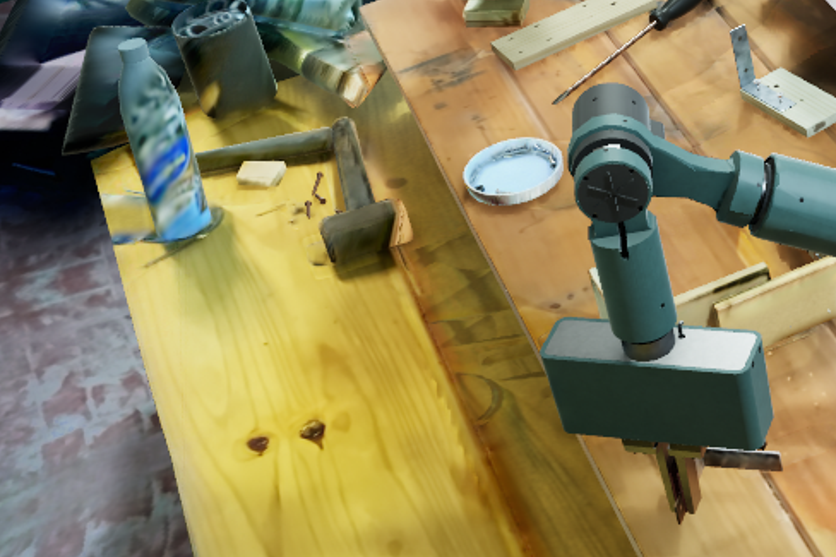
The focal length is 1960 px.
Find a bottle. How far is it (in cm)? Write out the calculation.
Position in the image: (170, 172)
Edges: (130, 39), (188, 237)
Size in the image = √((188 − 130)² + (237 − 39)²) = 206 px
Physical size ≈ 23.4 cm
Depth = focal length × physical size / size in the image = 1960 × 23.4 / 206 = 222.6 cm
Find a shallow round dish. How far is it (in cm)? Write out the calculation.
Position in the image: (511, 170)
Edges: (464, 181), (561, 161)
Size in the image = √((561 − 464)² + (181 − 161)²) = 99 px
Physical size ≈ 9.9 cm
Depth = focal length × physical size / size in the image = 1960 × 9.9 / 99 = 196.0 cm
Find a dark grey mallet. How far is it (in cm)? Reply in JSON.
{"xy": [352, 237], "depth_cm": 208.5}
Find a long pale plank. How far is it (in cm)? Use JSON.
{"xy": [591, 16], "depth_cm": 213.1}
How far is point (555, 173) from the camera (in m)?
1.89
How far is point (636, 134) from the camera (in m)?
1.30
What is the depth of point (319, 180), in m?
2.23
